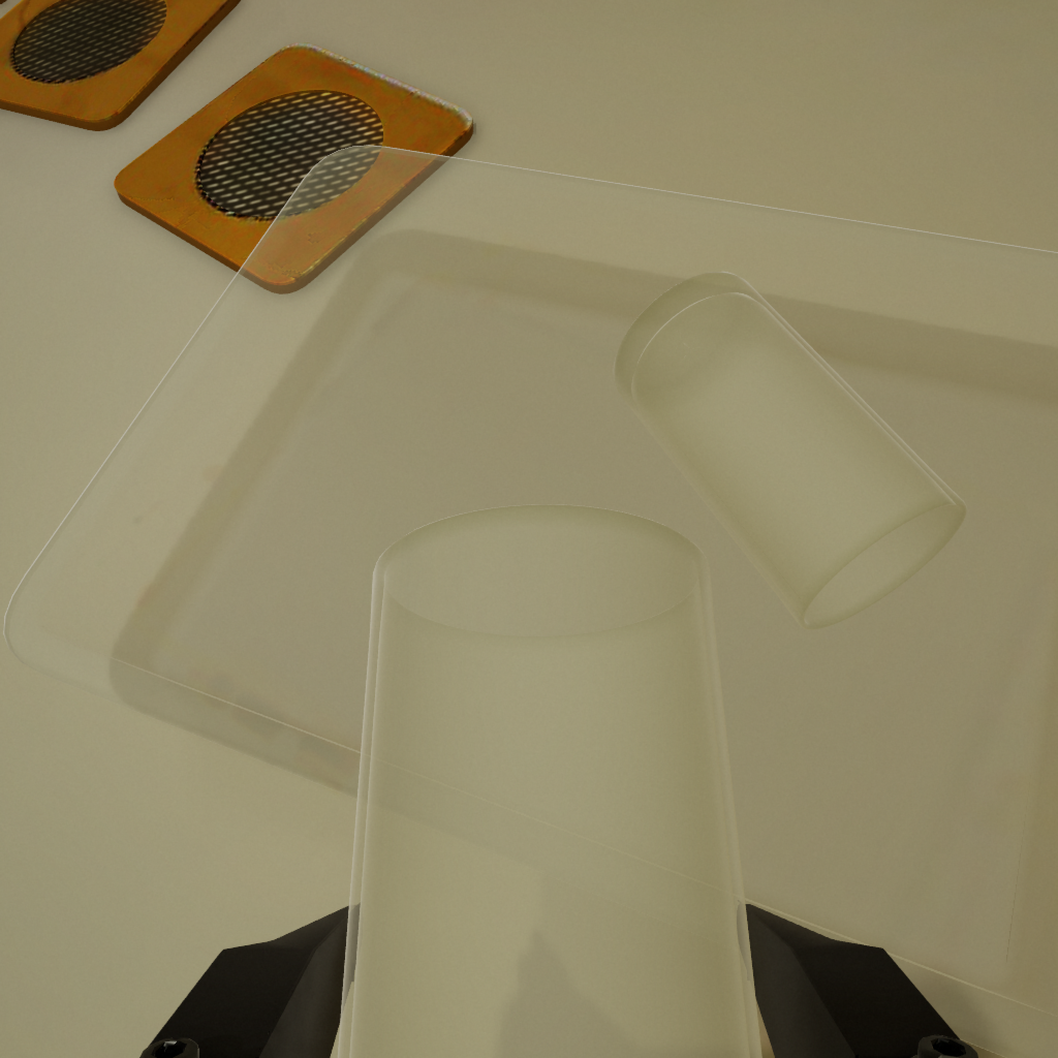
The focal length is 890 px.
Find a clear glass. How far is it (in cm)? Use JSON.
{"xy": [596, 901], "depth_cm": 11.5}
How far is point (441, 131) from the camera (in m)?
0.461
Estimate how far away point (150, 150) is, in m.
0.485
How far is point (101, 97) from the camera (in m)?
0.516
